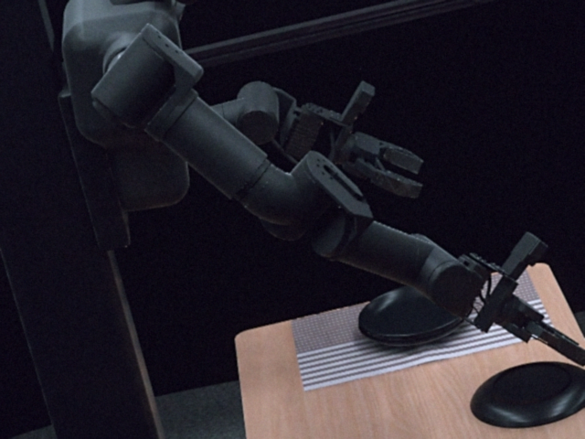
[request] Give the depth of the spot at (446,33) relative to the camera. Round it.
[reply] About 4.4 metres
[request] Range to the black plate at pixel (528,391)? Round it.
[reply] About 3.4 metres
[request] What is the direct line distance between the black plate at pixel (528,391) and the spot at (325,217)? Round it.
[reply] About 0.5 metres
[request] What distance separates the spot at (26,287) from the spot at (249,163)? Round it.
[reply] About 0.5 metres
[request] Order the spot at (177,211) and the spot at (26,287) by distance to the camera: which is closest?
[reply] The spot at (26,287)
